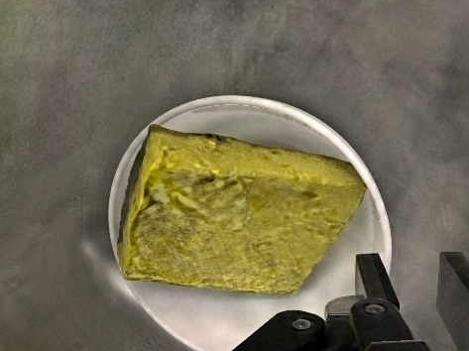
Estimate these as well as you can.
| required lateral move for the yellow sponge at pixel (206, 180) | left |
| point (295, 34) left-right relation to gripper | left |
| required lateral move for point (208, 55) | left |
